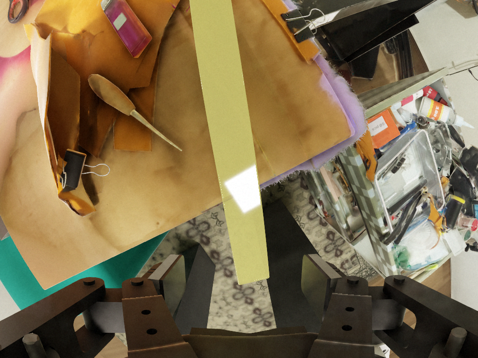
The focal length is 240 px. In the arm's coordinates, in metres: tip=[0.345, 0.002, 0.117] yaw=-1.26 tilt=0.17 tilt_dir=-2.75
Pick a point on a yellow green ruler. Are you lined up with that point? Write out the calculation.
Yellow green ruler: pixel (239, 212)
Where the gripper would land: (240, 214)
Offset right in the image ≈ -0.002 m
Offset up in the image ≈ 0.002 m
Image right, in the arm's axes = (cos(yaw), sin(yaw)) = (cos(-1.26), sin(-1.26)) = (0.306, -0.952)
Image up, in the arm's axes = (-sin(yaw), cos(yaw)) = (0.952, 0.306)
Move = offset right × image right + offset up × image up = -0.002 × (0.306, -0.952) + 0.002 × (0.952, 0.306) = (0.001, 0.003) m
New position = tip + move = (0.345, 0.002) + (0.001, 0.003) = (0.346, 0.005) m
Distance to move = √(0.001² + 0.003²) = 0.003 m
Lined up (within 0.02 m)? 0.003 < 0.02, so yes
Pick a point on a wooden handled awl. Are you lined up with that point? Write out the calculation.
Wooden handled awl: pixel (100, 84)
Where the gripper would land: (240, 214)
Offset right in the image ≈ -0.128 m
Offset up in the image ≈ 0.124 m
Image right, in the arm's axes = (cos(yaw), sin(yaw)) = (cos(-1.26), sin(-1.26)) = (0.306, -0.952)
Image up, in the arm's axes = (-sin(yaw), cos(yaw)) = (0.952, 0.306)
Move = offset right × image right + offset up × image up = -0.128 × (0.306, -0.952) + 0.124 × (0.952, 0.306) = (0.079, 0.160) m
New position = tip + move = (0.345, 0.002) + (0.079, 0.160) = (0.424, 0.162) m
Distance to move = √(0.079² + 0.160²) = 0.178 m
Lined up (within 0.02 m)? 0.178 ≥ 0.02, so no
